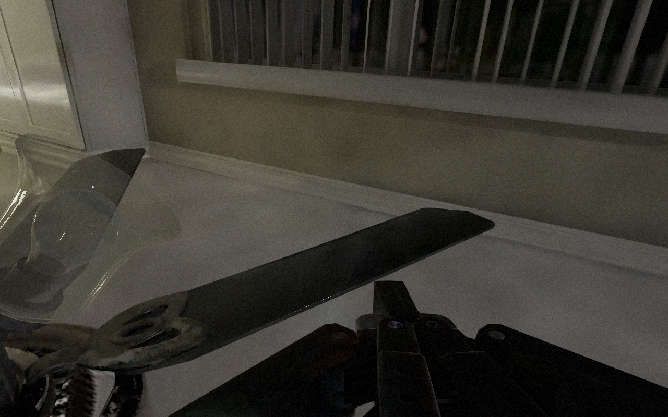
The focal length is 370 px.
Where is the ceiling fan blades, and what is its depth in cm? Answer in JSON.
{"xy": [184, 324], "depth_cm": 35.5}
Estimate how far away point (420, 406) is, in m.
0.075
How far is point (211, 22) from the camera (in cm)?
146.1
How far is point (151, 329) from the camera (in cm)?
34.8
